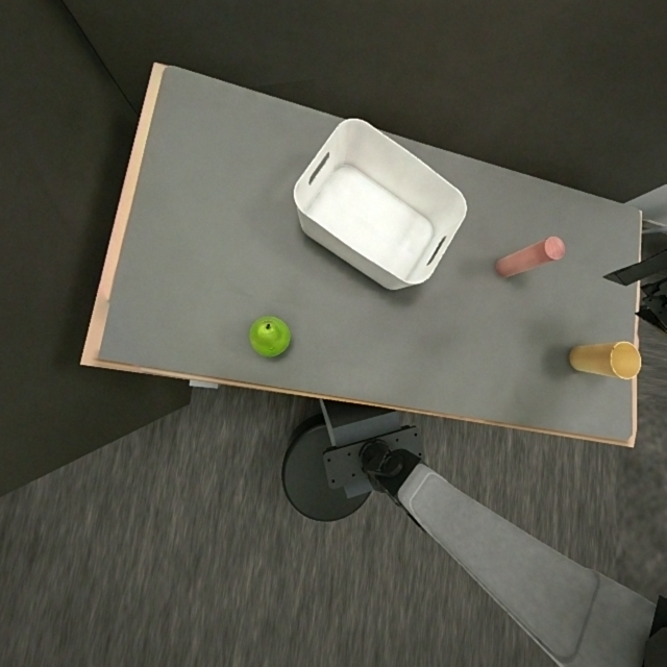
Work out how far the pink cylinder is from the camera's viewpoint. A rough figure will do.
44 centimetres
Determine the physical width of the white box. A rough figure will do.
29 centimetres
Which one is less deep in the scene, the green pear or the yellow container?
The green pear
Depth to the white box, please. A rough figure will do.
46 centimetres
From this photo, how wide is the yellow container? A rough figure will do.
7 centimetres
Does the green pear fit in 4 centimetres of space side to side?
No
